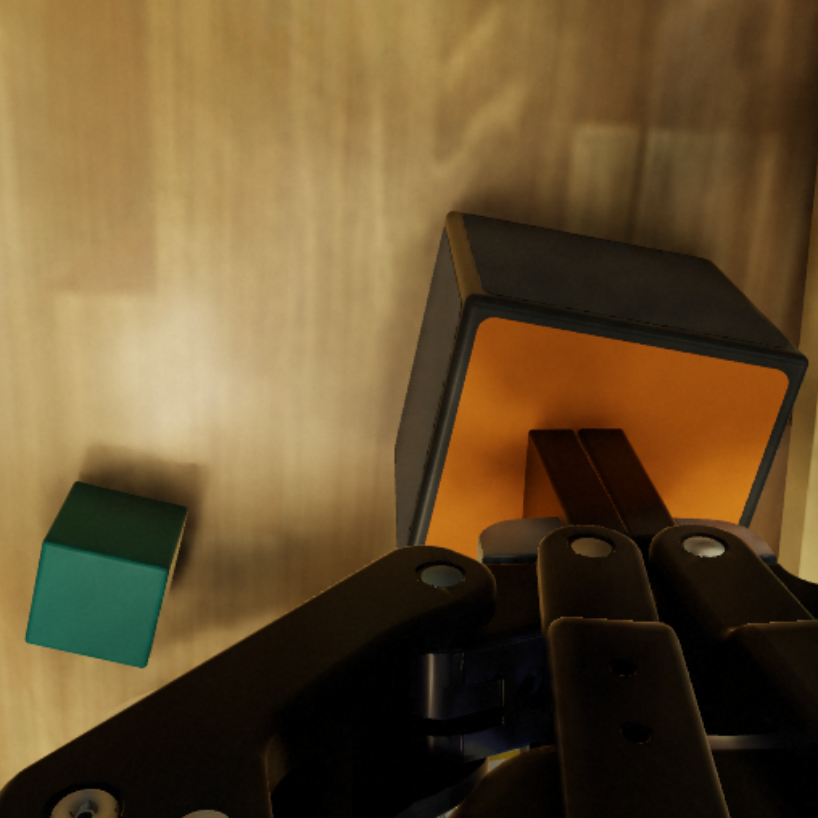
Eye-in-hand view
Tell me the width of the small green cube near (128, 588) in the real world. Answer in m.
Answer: I'd say 0.026 m.
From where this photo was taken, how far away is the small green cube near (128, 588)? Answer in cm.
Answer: Roughly 21.4 cm from the viewpoint.
